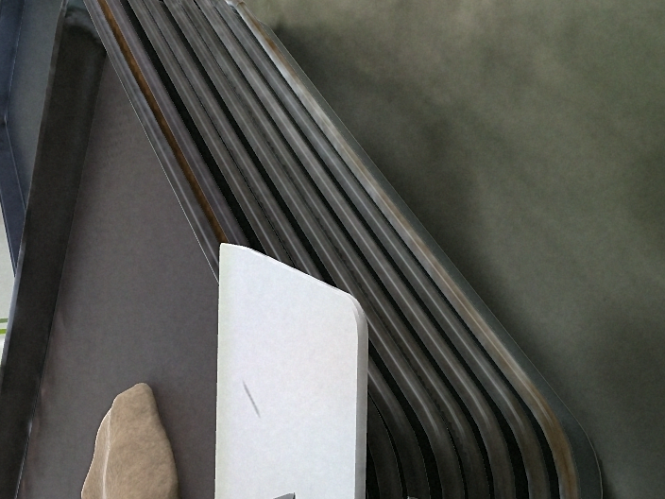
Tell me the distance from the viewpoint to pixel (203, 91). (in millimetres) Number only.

421

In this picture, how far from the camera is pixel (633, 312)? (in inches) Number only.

12

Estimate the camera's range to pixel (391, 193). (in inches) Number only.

17

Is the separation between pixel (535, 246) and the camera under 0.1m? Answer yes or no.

no

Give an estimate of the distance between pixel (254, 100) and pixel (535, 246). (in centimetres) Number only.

16

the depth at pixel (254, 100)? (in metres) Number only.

0.43

